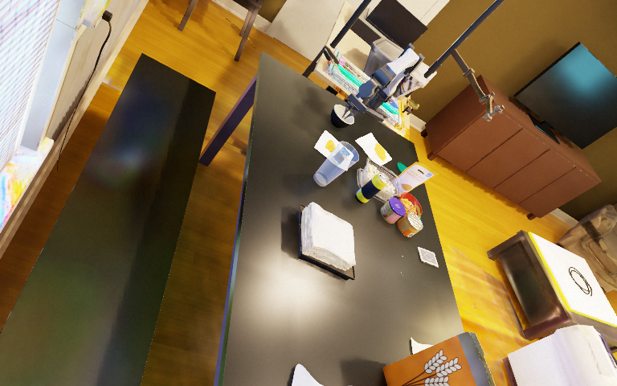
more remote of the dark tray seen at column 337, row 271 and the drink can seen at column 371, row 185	the drink can
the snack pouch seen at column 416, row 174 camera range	1.89 meters
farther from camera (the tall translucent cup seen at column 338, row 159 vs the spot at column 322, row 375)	the tall translucent cup seen at column 338, row 159
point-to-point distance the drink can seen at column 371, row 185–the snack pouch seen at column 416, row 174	0.31 meters
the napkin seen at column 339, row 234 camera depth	1.40 meters
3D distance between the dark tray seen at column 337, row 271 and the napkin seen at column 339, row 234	0.12 meters
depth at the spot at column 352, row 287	1.43 meters
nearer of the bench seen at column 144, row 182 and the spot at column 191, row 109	the bench seen at column 144, row 182
